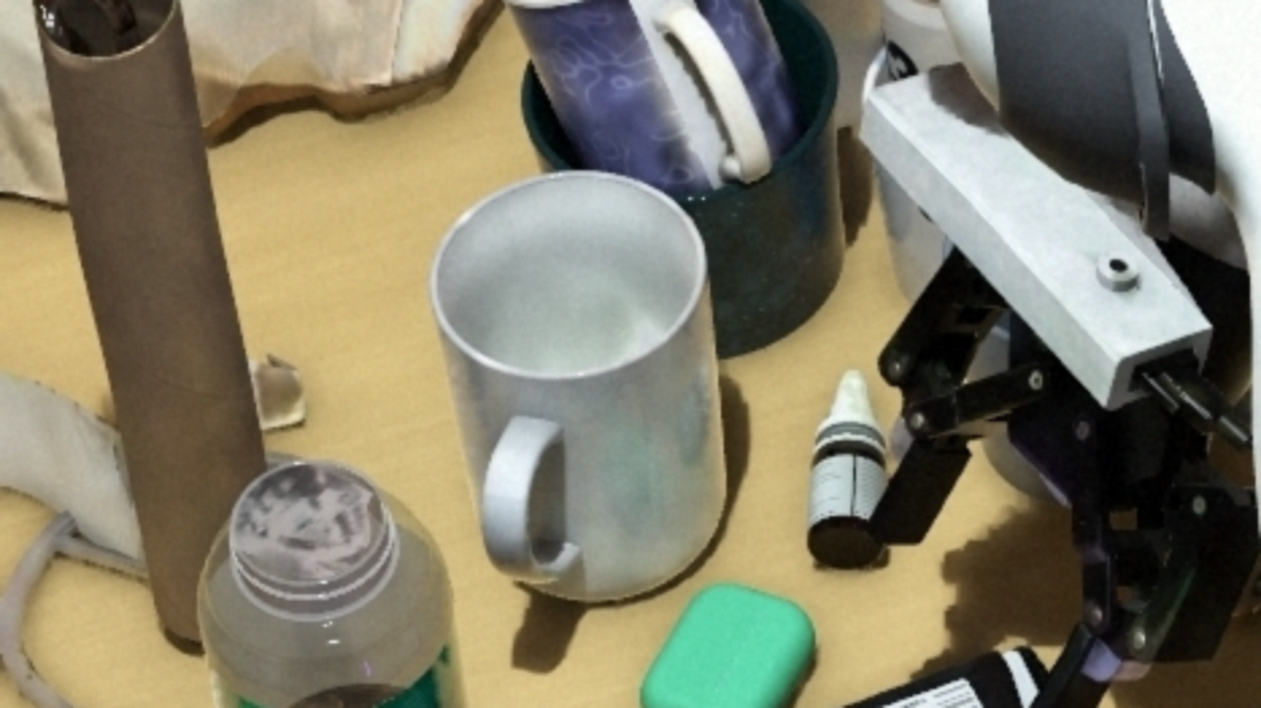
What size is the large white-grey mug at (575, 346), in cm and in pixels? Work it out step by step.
Physical span ≈ 14.2 cm
Endpoints: (556, 172), (603, 599)
Apparent span = sqrt((603 - 556)^2 + (599 - 172)^2) = 430 px
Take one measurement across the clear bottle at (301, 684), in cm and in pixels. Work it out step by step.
Physical span ≈ 7.9 cm
Endpoints: (213, 700), (464, 656)
Apparent span = sqrt((464 - 213)^2 + (700 - 656)^2) = 255 px
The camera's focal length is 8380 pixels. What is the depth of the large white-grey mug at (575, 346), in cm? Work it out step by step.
Distance = focal length * physical span / apparent span = 8380 * 14.2 / 430 = 276.7 cm
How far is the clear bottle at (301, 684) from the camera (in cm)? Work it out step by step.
Distance = focal length * physical span / apparent span = 8380 * 7.9 / 255 = 259.6 cm
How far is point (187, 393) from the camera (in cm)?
264.9
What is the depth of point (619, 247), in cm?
273.4
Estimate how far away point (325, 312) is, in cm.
284.6
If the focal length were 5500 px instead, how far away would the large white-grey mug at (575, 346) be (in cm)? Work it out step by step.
Distance = focal length * physical span / apparent span = 5500 * 14.2 / 430 = 181.6 cm
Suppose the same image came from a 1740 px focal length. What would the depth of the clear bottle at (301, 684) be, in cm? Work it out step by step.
Distance = focal length * physical span / apparent span = 1740 * 7.9 / 255 = 53.9 cm
